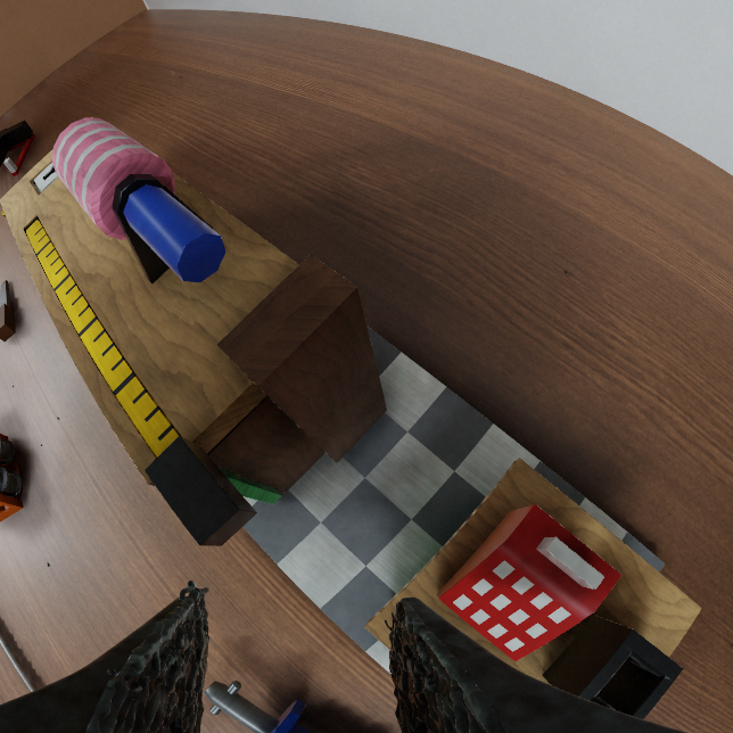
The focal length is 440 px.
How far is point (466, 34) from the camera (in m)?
0.340
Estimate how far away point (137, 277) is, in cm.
15.1
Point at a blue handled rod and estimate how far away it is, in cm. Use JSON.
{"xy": [196, 260], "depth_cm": 10.7}
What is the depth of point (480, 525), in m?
0.123
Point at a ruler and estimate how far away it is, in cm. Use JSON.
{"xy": [192, 467], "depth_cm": 10.3}
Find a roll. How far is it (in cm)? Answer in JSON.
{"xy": [103, 155], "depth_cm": 12.1}
